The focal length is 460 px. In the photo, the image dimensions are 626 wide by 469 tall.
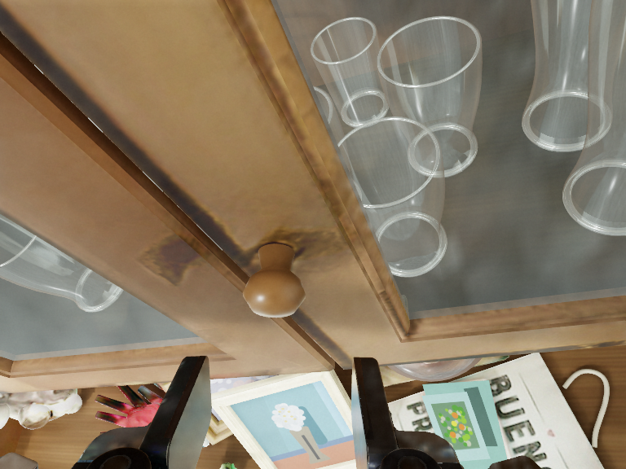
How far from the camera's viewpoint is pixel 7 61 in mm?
117

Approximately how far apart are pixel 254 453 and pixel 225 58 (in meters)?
0.583

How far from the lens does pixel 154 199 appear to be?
0.167 meters

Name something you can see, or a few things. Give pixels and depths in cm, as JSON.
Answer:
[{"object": "red glove", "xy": [143, 414], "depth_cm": 71.5}]

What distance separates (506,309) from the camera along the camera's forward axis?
280 mm

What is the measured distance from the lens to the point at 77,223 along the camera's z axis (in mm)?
177

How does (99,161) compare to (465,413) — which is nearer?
(99,161)

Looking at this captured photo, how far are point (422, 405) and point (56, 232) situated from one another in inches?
22.14

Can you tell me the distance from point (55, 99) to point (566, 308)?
10.78 inches

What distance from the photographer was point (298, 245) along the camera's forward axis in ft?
0.633

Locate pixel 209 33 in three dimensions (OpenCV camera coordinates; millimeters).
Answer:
(-25, -48, 109)

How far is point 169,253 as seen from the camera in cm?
19.6

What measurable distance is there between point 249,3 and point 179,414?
0.311 feet

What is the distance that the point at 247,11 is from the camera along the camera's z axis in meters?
0.107

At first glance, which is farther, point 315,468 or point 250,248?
point 315,468

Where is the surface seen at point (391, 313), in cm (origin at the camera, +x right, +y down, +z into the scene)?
(4.5, 4.5, 26.2)

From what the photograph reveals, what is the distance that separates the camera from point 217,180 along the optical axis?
156 millimetres

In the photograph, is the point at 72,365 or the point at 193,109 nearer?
the point at 193,109
